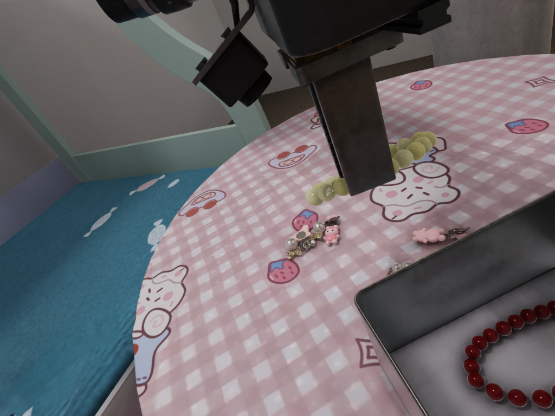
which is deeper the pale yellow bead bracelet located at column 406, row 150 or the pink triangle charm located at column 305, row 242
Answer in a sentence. That would be the pink triangle charm.
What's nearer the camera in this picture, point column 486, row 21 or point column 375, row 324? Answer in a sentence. Point column 375, row 324 is nearer the lens.
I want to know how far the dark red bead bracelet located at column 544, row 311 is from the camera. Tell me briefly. Maybe 19 centimeters.
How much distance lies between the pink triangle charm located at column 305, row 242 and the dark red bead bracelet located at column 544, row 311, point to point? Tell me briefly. Looks like 18 centimeters.
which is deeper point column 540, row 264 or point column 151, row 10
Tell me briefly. Probably point column 151, row 10.
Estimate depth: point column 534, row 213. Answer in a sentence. It's 18 centimeters away.
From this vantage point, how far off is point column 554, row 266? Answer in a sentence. I'd say 21 centimeters.
